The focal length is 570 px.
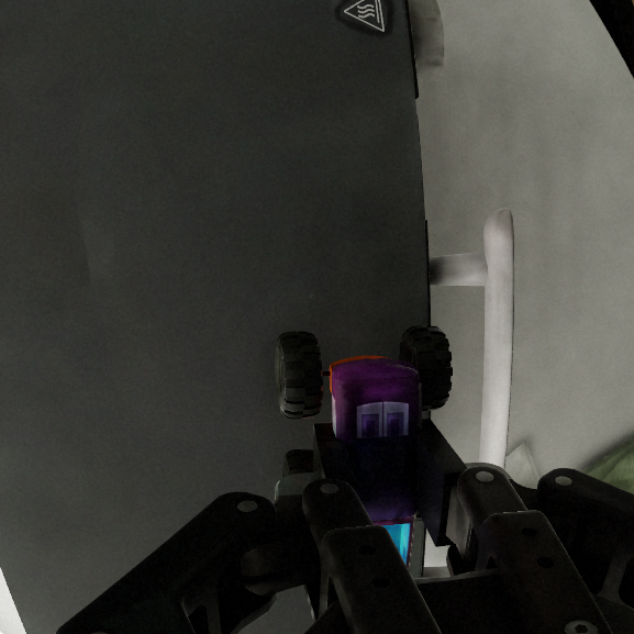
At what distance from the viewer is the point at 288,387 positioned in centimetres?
16.3

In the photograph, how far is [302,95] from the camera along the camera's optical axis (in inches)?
7.57

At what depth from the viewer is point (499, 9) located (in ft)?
1.263

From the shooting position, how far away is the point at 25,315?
7.80 inches

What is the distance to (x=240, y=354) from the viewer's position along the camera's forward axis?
211mm

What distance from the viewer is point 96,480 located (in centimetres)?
21.7

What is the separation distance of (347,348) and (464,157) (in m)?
0.254

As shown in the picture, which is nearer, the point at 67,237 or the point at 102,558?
the point at 67,237

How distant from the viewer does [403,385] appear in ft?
0.506

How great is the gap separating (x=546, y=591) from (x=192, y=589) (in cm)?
5.9

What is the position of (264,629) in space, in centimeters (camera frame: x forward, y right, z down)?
(24.4, -2.2, 15.0)

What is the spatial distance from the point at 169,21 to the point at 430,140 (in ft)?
0.860

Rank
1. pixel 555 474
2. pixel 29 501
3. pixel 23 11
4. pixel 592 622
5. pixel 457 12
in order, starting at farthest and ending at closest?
pixel 457 12 → pixel 29 501 → pixel 23 11 → pixel 555 474 → pixel 592 622

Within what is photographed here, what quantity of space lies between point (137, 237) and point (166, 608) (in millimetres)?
145

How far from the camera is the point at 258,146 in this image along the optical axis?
0.639 feet

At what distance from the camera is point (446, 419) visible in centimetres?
45.7

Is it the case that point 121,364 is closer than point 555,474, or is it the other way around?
point 555,474

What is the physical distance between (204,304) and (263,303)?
0.84 inches

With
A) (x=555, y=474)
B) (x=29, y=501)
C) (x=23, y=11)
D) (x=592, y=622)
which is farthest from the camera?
(x=29, y=501)

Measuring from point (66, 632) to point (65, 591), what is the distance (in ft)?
0.635

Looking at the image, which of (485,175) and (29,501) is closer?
(29,501)

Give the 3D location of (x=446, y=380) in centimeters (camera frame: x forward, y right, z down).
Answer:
(16.8, 3.9, 1.9)

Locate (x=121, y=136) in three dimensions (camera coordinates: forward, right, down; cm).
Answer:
(18.8, -6.9, -6.5)
